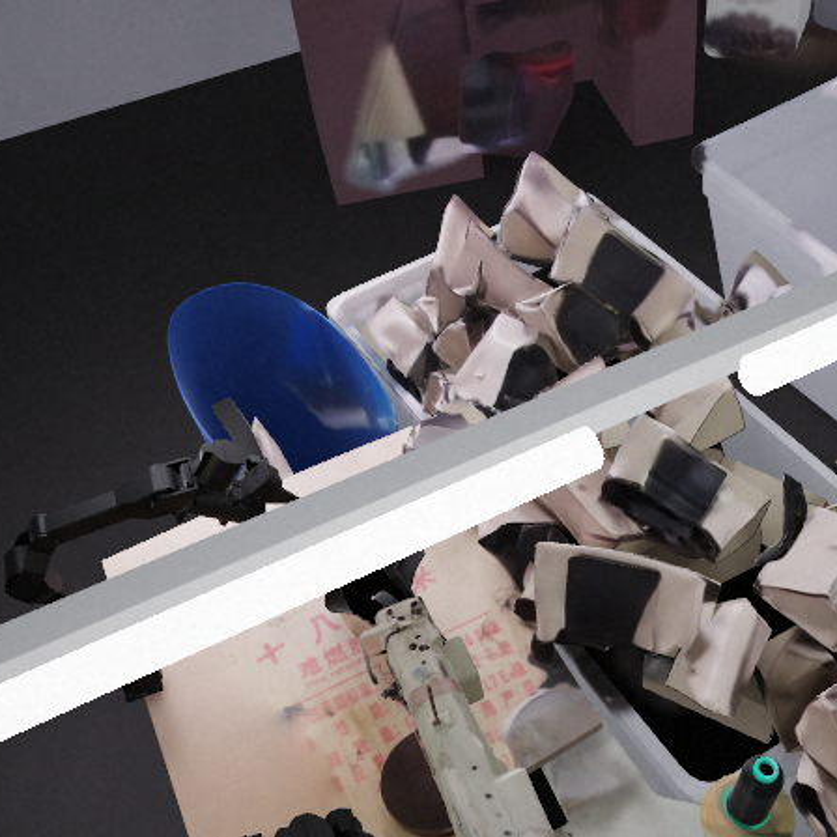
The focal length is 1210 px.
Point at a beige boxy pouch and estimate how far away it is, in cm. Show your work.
Location: (641, 475)
Edge pixels: (616, 454), (744, 543)
Span in the image = √((744 - 616)² + (543 - 454)²) = 156 px
Physical span ≈ 27.6 cm
Depth = focal length · physical span / span in the image = 1210 · 27.6 / 156 = 214.1 cm
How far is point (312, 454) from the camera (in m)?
3.399
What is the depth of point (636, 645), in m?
2.019
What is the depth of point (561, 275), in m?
2.564
